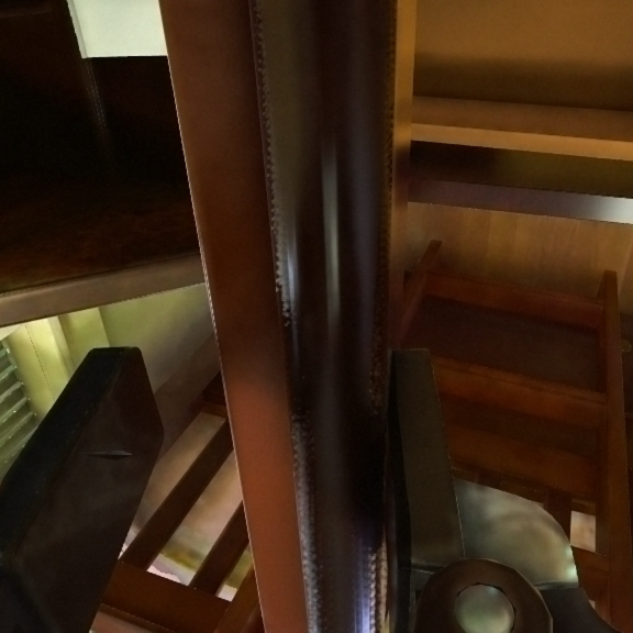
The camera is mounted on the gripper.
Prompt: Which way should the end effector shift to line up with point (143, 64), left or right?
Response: left

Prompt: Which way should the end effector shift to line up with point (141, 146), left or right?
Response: left

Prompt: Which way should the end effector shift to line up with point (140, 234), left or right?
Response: left

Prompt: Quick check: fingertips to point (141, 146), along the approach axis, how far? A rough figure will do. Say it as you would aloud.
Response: fifteen inches

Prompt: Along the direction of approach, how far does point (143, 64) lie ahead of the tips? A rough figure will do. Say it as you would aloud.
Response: fourteen inches

